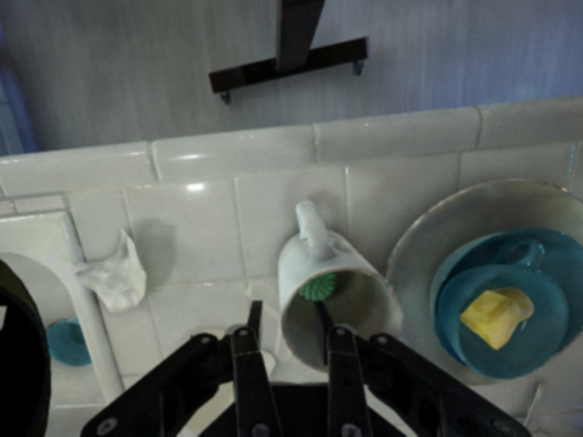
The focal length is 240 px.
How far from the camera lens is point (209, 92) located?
103.3 centimetres

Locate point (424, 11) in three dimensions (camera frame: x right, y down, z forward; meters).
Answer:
(0.536, -0.850, 1.039)

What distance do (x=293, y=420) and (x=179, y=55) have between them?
4.197ft

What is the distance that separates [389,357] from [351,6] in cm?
130.6

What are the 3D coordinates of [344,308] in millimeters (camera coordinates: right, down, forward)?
(49, 87, 237)

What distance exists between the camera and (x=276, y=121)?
1.084 m

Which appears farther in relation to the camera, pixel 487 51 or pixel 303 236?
pixel 487 51

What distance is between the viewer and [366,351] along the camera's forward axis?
0.121 m

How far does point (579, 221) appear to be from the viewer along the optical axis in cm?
24.8

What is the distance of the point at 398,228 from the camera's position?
262 millimetres

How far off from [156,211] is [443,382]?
251 mm

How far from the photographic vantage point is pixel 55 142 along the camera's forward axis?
40.19 inches

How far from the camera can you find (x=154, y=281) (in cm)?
25.4

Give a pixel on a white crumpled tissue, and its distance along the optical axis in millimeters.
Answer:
[115, 276], 231 millimeters

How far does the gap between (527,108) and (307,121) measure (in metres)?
0.927

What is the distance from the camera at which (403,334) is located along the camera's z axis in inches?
10.80

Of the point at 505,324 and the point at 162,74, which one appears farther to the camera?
the point at 162,74

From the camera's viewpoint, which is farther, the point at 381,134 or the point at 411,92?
the point at 411,92
